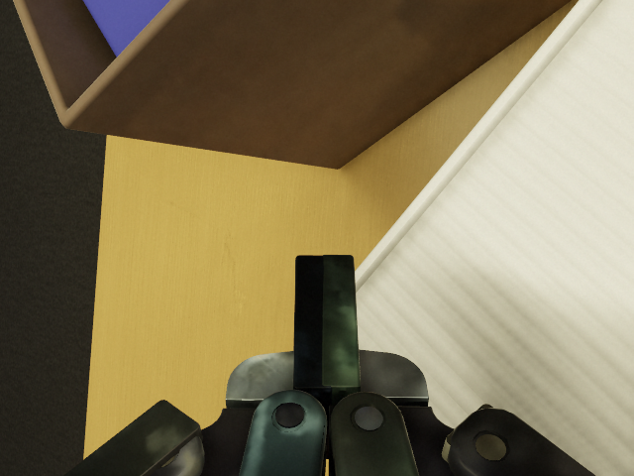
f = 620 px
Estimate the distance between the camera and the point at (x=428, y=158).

Approximately 481 millimeters.

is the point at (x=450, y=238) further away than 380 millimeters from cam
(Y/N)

N.

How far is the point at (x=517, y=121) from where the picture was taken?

Approximately 169 millimeters.

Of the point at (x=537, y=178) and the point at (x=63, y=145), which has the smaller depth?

The point at (x=537, y=178).

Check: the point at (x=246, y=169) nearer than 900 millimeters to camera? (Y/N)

Y.

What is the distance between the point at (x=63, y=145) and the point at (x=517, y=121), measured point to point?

Approximately 1890 millimeters.

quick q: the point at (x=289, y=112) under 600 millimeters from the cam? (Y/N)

Y.

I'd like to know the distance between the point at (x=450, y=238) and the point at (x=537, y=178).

Approximately 29 millimeters.

